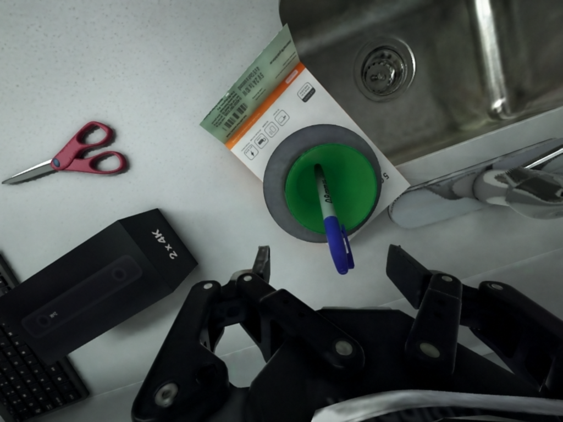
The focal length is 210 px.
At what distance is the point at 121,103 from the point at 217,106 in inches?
6.68

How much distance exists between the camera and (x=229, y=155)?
0.964 ft

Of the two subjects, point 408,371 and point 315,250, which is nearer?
point 408,371

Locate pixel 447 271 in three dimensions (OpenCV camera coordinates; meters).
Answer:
(0.254, 0.092, 0.325)

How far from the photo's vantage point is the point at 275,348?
90mm

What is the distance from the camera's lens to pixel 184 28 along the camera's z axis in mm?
265

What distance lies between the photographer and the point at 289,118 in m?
0.24

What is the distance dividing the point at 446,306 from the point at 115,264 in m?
0.30

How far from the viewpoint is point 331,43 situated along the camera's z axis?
1.315 feet

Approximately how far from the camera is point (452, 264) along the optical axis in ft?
1.06

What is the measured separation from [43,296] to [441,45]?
2.397 feet

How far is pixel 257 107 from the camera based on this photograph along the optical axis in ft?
0.79

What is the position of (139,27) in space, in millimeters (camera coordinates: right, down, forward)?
(-177, -229, 265)

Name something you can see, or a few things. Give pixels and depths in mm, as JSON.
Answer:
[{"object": "scissors", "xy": [69, 158], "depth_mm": 287}, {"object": "marker", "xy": [325, 209], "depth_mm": 191}, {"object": "sink drain strainer", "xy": [378, 76], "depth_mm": 426}, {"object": "faucet", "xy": [491, 185], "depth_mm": 256}]

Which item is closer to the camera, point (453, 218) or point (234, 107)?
point (234, 107)

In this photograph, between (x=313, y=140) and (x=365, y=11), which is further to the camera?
(x=365, y=11)

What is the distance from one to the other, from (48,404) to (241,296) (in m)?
0.53

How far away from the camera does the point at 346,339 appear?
6.7 centimetres
